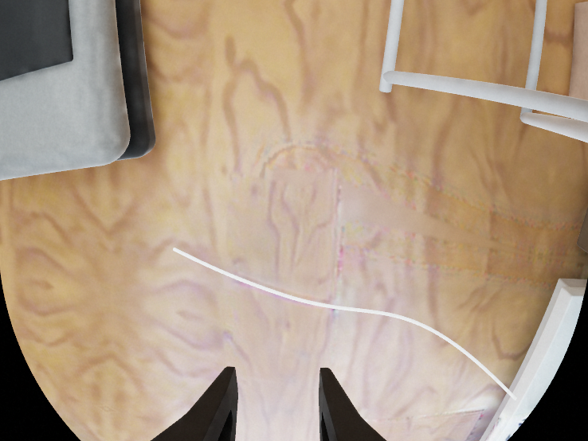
Determine whether the surface at (121, 77) is positioned farther from the camera than the surface at (135, 153).
Answer: No.
Looking at this photo, what's the depth of the surface at (47, 76)?
Answer: Roughly 41.0 cm.
How far back from the lens is the surface at (141, 118)?
Answer: Roughly 52.5 cm.
For the log: distance between the surface at (340, 393) and the surface at (4, 31)?
Answer: Roughly 54.6 cm.
From the camera, how far is the surface at (340, 393)?
Answer: Roughly 10.7 cm.
Work out how far the surface at (4, 31) is from the camera's viewpoint.
Answer: Roughly 38.1 cm.
From where this photo was taken, how far away is the surface at (84, 27)?
Answer: Roughly 39.6 cm.
Can you estimate how far the surface at (135, 153) is from the surface at (84, 27)?
Answer: Roughly 19.4 cm.
